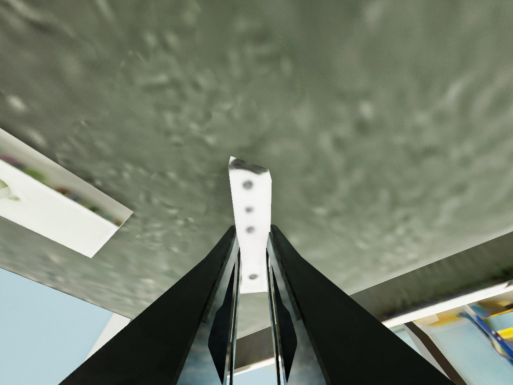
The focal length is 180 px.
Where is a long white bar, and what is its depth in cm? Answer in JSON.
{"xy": [26, 186], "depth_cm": 8.5}
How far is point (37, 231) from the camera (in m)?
0.100
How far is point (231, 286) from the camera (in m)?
0.082
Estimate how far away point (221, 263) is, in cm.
6.0
